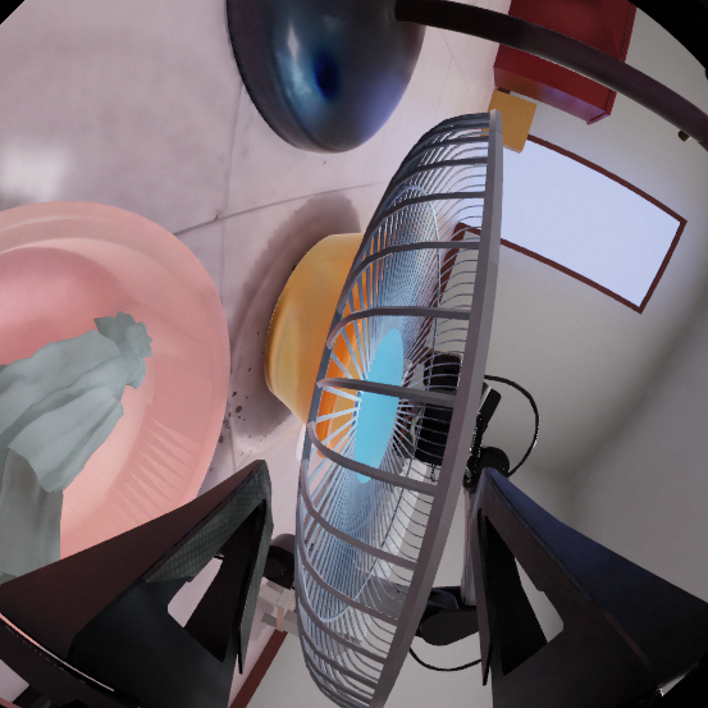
lens-to-wire fan guard at column 388, row 346 distance (centimetres) ... 20.8
distance the point at column 122, row 461 to the wire fan guard at column 388, row 346 (centimetres) ... 24.7
the point at column 165, row 300 z distance from camera (centimetres) ... 19.6
the point at column 474, row 607 camera depth (centimetres) ... 38.2
the point at column 165, row 300 to the point at column 474, row 607 dist (centimetres) ... 52.8
the point at column 310, row 383 distance from viewpoint (centimetres) ... 42.9
the point at column 95, row 337–the point at column 310, row 383 distance (centimetres) ... 29.2
farther-by the point at column 95, row 337 vs the point at column 484, row 603 (centimetres) ... 8.6
